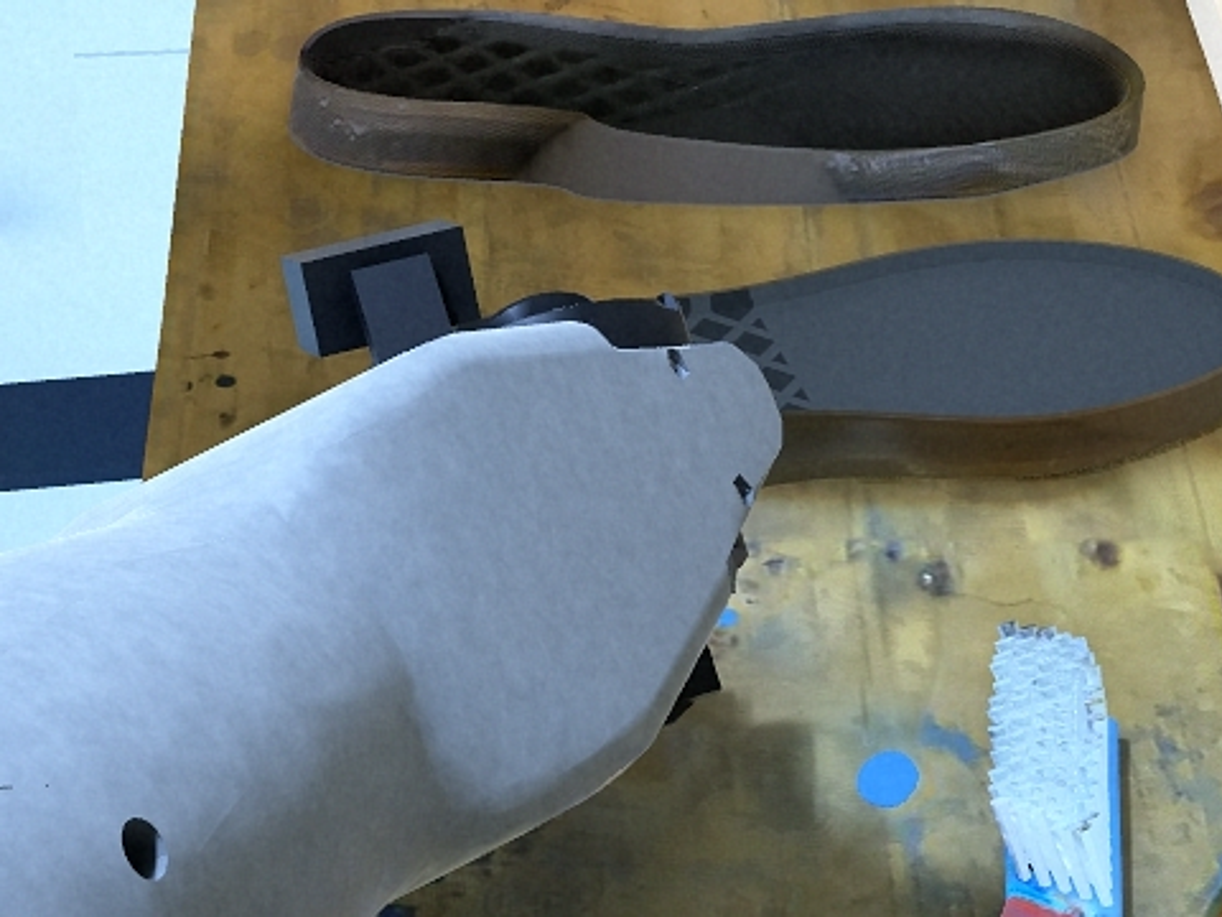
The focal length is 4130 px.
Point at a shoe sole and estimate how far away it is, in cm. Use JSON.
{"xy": [1039, 90], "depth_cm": 137.2}
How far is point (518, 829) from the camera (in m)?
0.762
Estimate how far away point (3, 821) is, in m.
0.622
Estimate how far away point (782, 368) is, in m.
1.236
